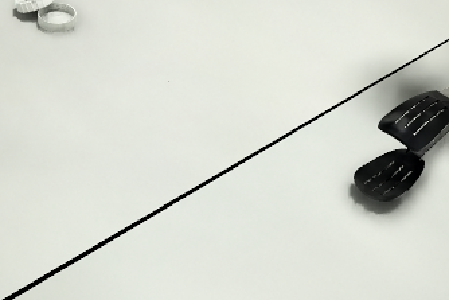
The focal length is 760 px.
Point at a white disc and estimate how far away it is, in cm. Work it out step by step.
Location: (59, 14)
Opposite edges: (37, 17), (76, 17)
Apparent size = 76 − 37 = 39 px
Physical size ≈ 4.0 cm
Distance = focal length × physical size / apparent size = 760 × 4.0 / 39 = 77.9 cm
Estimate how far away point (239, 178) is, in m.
0.669
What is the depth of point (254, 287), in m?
0.581
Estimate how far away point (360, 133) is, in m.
0.735
